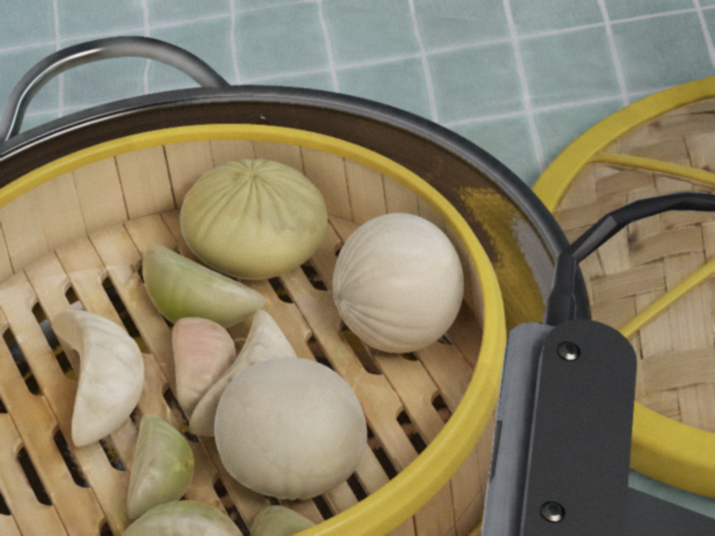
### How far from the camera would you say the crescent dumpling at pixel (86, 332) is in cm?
about 90.0cm

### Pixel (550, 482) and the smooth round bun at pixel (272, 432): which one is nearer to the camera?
pixel (550, 482)

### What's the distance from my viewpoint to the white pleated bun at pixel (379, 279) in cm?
about 89.1cm

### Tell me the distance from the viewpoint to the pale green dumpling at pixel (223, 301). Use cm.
about 92.3cm

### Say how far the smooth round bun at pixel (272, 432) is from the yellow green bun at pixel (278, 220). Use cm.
about 11.1cm

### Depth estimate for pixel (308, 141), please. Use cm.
about 95.1cm

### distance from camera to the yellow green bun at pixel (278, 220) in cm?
about 93.2cm

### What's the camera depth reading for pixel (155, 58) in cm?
about 100.3cm

